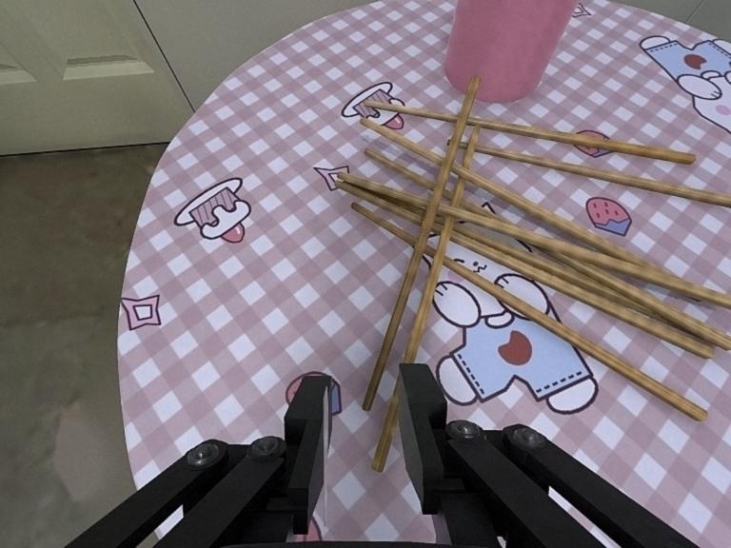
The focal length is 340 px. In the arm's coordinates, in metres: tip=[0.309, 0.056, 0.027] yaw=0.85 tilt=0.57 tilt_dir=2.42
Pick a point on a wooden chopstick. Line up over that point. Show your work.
Wooden chopstick: at (461, 127)
Going straight down, the gripper lands at: (365, 411)
Gap right in the image ≈ 0.066 m
Gap up in the image ≈ 0.179 m
Image right, in the arm's axes = (cos(yaw), sin(yaw)) = (cos(0.85), sin(0.85)) = (0.660, 0.751)
Image up, in the arm's axes = (-sin(yaw), cos(yaw)) = (-0.751, 0.660)
Move = gap right × image right + gap up × image up = 0.066 × (0.660, 0.751) + 0.179 × (-0.751, 0.660) = (-0.091, 0.168) m
New position = tip + move = (0.309, 0.056) + (-0.091, 0.168) = (0.218, 0.224) m
Distance to move = √((-0.091)² + 0.168²) = 0.191 m
Lined up before moving (within 0.02 m)? 0.191 ≥ 0.02, so no
